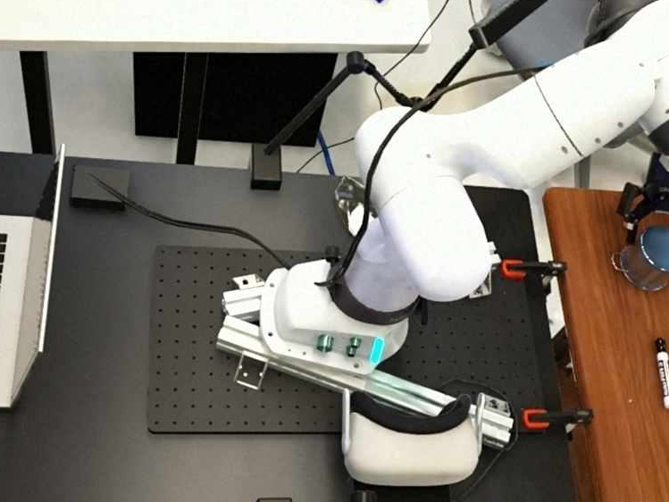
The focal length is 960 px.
- line length pixel [264, 315] to the orange black clamp located at [517, 268]: 1.5 feet
- camera depth of pixel [264, 315]: 4.6 feet
- distance from camera to the orange black clamp located at [517, 268]: 5.3 feet
- pixel [607, 115] observed depth: 3.4 feet
